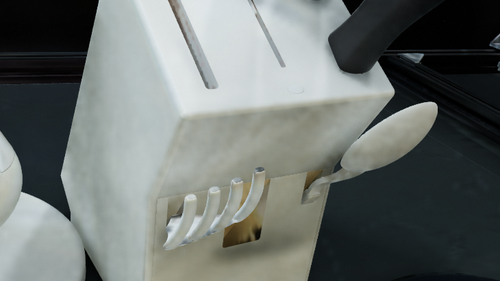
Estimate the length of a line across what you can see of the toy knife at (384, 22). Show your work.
Physical size ≈ 1.4 cm
Edges: (363, 0), (397, 36)
Size in the image = sqrt((397 - 363)^2 + (36 - 0)^2) = 50 px
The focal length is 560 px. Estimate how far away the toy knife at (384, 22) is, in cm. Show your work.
Depth = focal length * physical size / size in the image = 560 * 1.4 / 50 = 15.7 cm
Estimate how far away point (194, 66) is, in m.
0.146
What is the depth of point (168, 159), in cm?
15.3
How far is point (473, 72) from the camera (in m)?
0.574
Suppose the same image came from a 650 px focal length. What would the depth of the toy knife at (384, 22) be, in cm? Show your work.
Depth = focal length * physical size / size in the image = 650 * 1.4 / 50 = 18.2 cm
